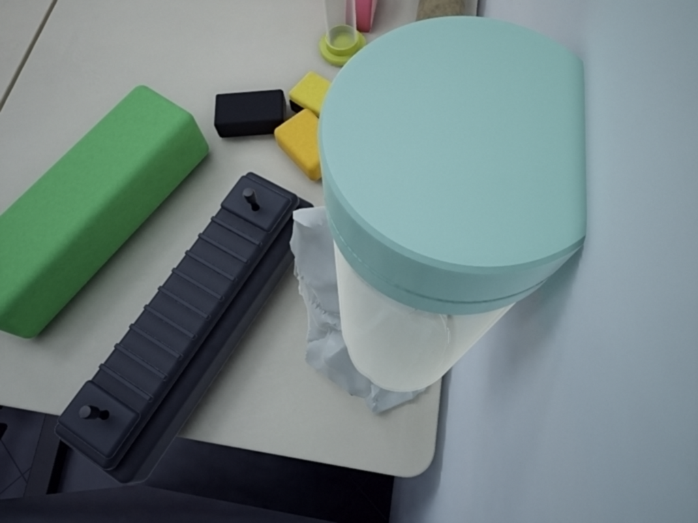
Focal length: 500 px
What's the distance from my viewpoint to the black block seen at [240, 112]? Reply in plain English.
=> From where the picture was taken, the black block seen at [240, 112] is about 38.2 centimeters away.
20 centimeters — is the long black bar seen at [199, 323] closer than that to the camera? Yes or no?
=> no
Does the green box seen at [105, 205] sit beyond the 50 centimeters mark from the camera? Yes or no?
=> no
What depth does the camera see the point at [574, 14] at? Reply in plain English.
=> The point at [574, 14] has a depth from the camera of 14.7 centimeters.
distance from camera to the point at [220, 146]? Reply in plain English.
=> The point at [220, 146] is at a depth of 39.3 centimeters.
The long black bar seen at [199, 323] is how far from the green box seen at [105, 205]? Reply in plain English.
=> The Euclidean distance from the green box seen at [105, 205] to the long black bar seen at [199, 323] measures 10.7 centimeters.
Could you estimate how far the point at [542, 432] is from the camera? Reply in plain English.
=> Relative to the camera, the point at [542, 432] sits at a depth of 12.5 centimeters.
